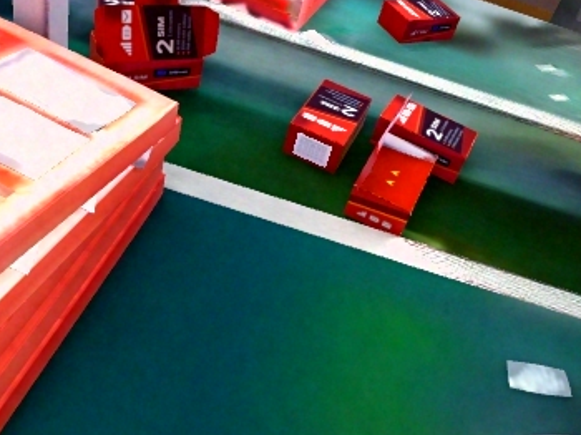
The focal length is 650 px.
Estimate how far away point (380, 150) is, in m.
0.95
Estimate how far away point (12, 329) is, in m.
0.52
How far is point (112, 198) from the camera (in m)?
0.60
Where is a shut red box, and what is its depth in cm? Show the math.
Pixel: (409, 15)
Edge pixels: (377, 21), (459, 18)
Span in pixels = √((459 − 377)² + (21 − 18)²) = 82 px
Real span ≈ 16.7 cm
Depth = focal length × real span / span in pixels = 650 × 16.7 / 82 = 132.4 cm
